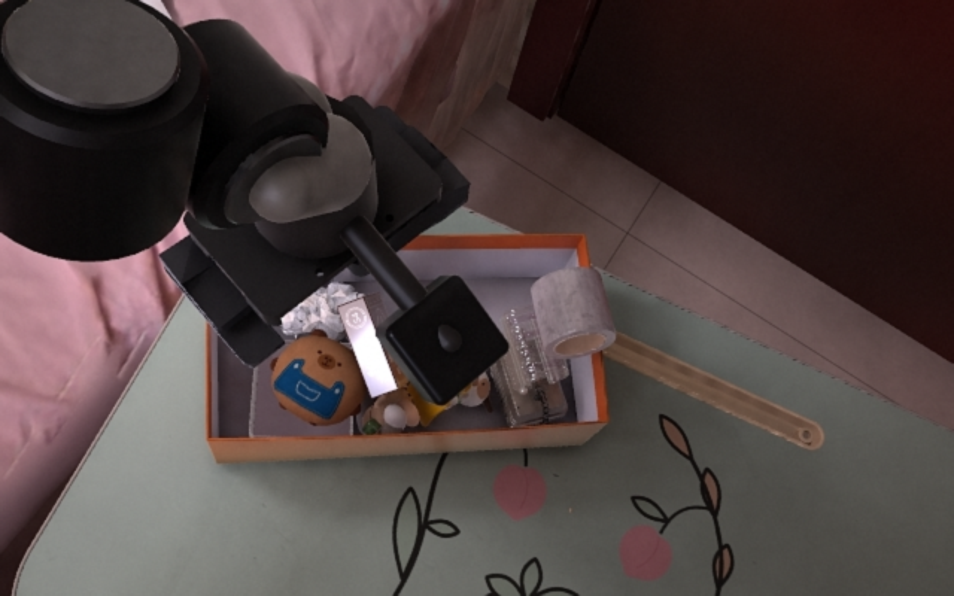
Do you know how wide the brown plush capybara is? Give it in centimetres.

5.4 centimeters

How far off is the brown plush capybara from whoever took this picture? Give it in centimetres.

61.5 centimeters

